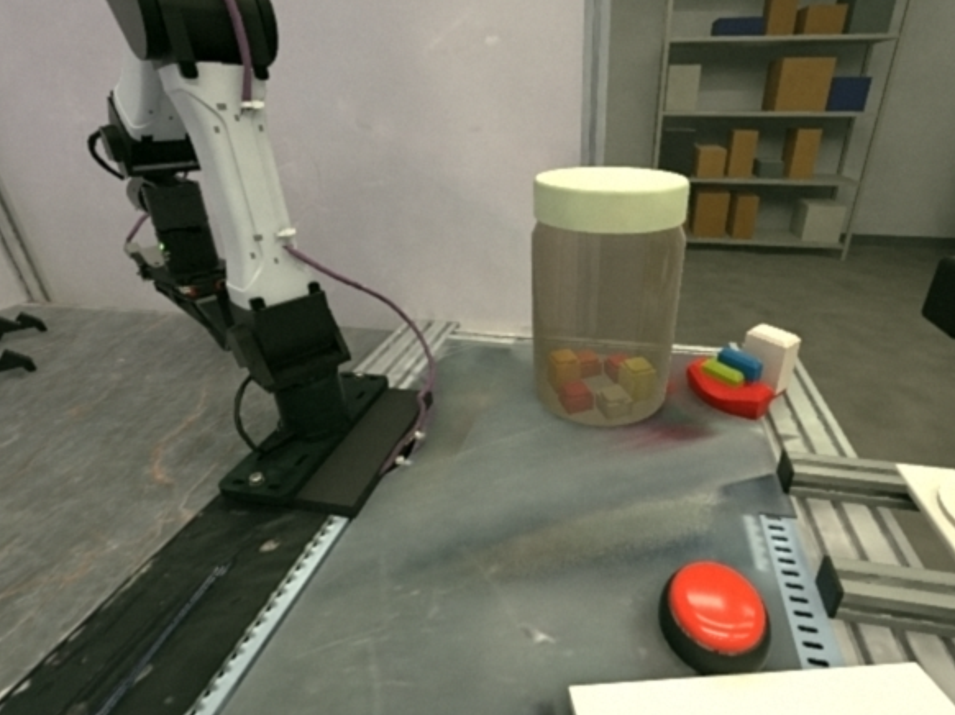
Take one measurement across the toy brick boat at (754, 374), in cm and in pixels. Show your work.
Physical span: about 12.2 cm
Endpoints: (704, 403), (797, 350)
Span in pixels = sqrt((797 - 704)^2 + (403 - 350)^2) = 107 px
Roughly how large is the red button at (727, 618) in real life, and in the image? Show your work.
Physical span: about 7.3 cm
Endpoints: (659, 623), (769, 615)
Span in pixels = sqrt((769 - 659)^2 + (623 - 615)^2) = 110 px
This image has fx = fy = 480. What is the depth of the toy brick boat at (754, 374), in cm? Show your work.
Depth = focal length * physical span / span in pixels = 480 * 12.2 / 107 = 54.7 cm
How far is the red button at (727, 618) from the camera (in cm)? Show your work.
Depth = focal length * physical span / span in pixels = 480 * 7.3 / 110 = 31.9 cm
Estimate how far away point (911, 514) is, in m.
1.393
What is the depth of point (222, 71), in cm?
37.1
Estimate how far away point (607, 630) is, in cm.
33.4
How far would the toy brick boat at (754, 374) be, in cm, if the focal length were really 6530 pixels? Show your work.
Depth = focal length * physical span / span in pixels = 6530 * 12.2 / 107 = 744.5 cm
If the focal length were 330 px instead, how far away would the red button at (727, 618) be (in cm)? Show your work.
Depth = focal length * physical span / span in pixels = 330 * 7.3 / 110 = 21.9 cm
